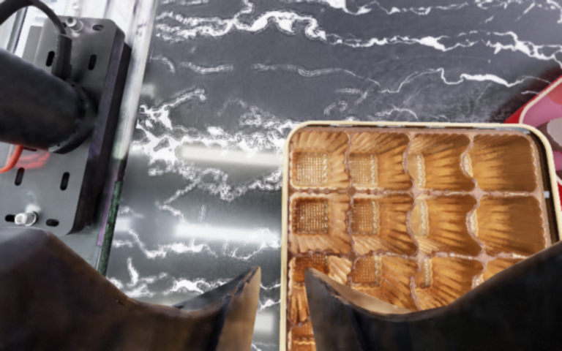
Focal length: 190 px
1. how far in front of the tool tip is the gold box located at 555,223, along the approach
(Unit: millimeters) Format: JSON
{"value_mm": 22}
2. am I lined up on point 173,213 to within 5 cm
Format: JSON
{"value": false}
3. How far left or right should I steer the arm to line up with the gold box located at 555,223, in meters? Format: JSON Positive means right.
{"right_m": 0.182}
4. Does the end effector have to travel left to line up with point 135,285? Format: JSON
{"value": true}
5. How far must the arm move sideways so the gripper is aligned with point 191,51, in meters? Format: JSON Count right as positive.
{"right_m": -0.096}
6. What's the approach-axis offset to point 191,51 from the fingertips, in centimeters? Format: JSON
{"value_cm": 15.7}
